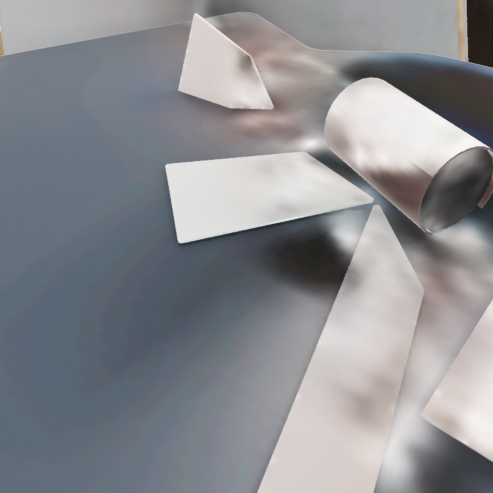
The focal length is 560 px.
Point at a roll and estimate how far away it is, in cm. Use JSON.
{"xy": [436, 188], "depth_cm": 13.6}
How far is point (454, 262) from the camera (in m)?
0.138
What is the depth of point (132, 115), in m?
0.196
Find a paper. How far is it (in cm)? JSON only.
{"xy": [215, 187], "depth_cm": 15.9}
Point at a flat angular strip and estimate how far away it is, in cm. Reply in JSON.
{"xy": [352, 421], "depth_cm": 10.2}
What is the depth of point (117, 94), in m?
0.208
